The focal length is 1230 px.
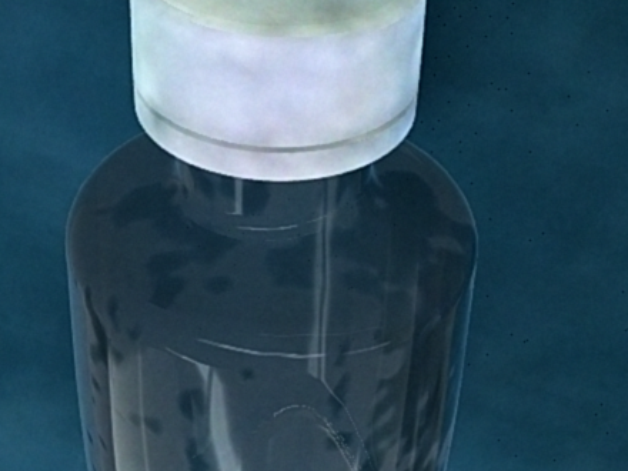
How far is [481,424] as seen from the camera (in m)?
0.212

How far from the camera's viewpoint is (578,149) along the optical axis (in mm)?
178

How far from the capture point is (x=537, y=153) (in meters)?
0.179

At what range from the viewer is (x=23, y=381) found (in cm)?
20.9

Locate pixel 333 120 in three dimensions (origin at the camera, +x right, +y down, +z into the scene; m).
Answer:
(0.002, -0.012, 0.127)

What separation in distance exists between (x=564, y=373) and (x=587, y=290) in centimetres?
1.8

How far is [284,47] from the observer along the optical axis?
0.397ft

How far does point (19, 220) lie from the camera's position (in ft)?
0.617

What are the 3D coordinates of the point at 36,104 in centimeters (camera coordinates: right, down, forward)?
(-3.9, -1.8, 17.6)

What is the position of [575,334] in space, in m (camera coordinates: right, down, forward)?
(0.042, 0.016, 0.199)

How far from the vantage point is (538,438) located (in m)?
0.214

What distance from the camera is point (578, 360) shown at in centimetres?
20.2

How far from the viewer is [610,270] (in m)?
0.191
